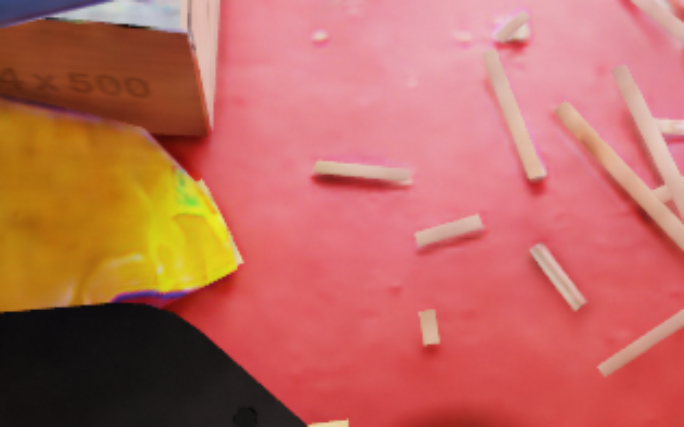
> How far would I have to move to get from the beige scrap at <556, 279> to the point at <373, 338> in a straight line?
Somewhere around 130 mm.
> What depth does the camera see the point at <373, 338> at?
Close to 1176 mm.
> Estimate the true distance between the point at <462, 242> and the point at <667, 334>.
The distance is about 152 mm.
> How far does the camera sit from the beige scrap at <556, 279>?
1165 mm or so.
> From where this photo was taken, how far away is the point at <667, 334>?
Roughly 1140 mm from the viewpoint.
> what depth is the point at <519, 218> at
About 1189 mm.
> Camera-to-point at <497, 247> range?
I'd say 1185 mm.
> Calculate the distance from the point at <33, 57> to the point at <343, 62>.
Best guess: 228 mm.
